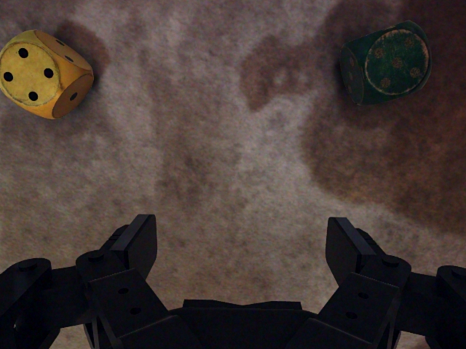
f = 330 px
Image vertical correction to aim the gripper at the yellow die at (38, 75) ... up
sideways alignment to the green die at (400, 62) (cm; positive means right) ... +11.1
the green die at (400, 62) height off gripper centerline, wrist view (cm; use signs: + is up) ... +8.1
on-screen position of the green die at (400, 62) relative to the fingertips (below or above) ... above
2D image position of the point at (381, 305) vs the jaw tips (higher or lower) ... lower
